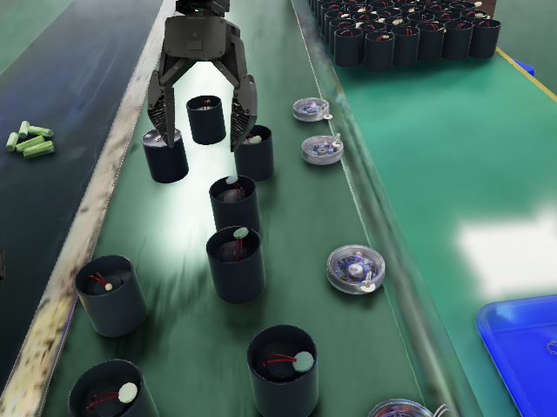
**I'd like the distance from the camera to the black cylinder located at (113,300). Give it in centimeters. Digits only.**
50.0

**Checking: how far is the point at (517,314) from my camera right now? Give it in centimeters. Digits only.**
49.7

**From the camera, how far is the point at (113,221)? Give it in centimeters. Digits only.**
69.9

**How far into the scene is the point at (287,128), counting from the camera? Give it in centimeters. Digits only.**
88.6

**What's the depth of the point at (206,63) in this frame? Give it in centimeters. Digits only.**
116.4

